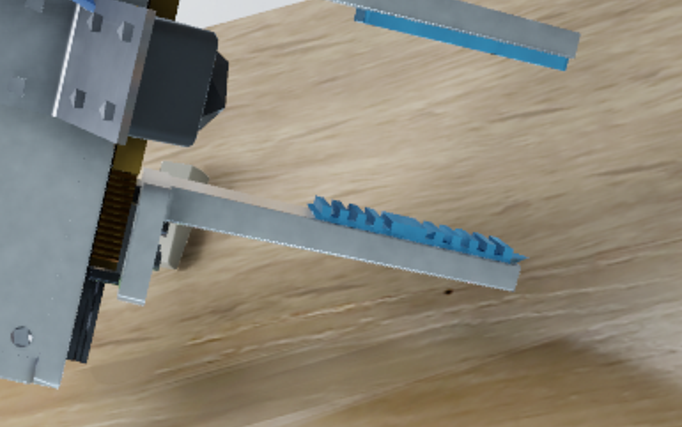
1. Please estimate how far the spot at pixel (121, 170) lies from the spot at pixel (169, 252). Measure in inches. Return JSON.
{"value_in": 4.0}
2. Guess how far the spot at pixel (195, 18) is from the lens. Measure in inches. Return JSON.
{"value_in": 61.0}
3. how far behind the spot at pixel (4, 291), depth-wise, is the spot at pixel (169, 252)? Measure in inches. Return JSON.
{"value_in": 4.7}
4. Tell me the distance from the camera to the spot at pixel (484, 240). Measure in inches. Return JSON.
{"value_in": 17.4}
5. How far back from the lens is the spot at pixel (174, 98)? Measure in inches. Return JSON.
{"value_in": 15.2}
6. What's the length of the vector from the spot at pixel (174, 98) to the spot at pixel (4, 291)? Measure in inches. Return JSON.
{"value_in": 2.5}
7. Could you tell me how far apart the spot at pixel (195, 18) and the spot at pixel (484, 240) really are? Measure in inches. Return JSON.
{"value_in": 44.4}
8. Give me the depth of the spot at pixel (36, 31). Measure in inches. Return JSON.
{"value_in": 16.0}
